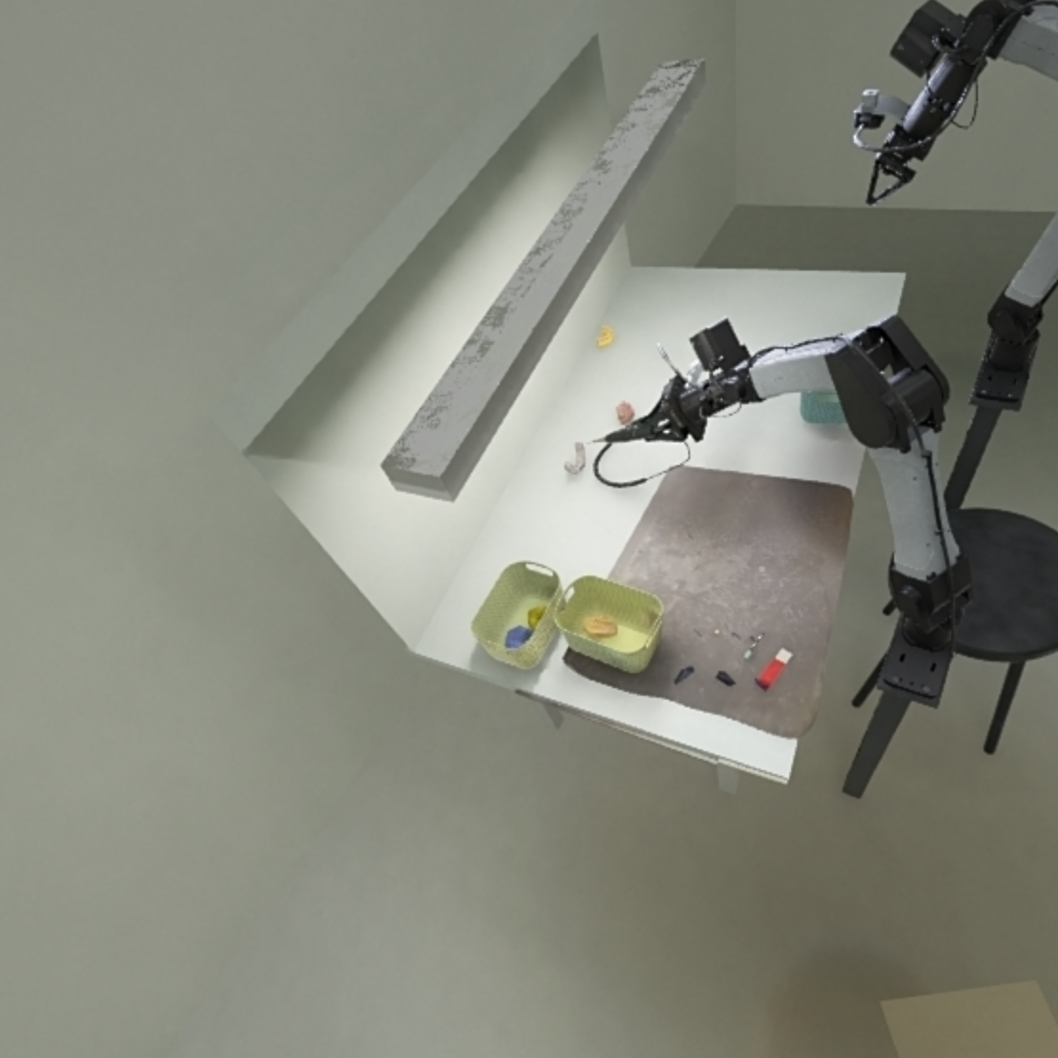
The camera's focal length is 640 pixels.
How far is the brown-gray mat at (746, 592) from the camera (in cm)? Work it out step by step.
Real span ≈ 37.5 cm
Endpoints: (619, 555), (834, 618)
Apparent span = √((834 − 619)² + (618 − 555)²) = 224 px
Depth = focal length × real span / apparent span = 640 × 37.5 / 224 = 107.1 cm
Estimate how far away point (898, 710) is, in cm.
111.1
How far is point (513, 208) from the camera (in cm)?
116.0
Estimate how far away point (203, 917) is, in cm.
154.0
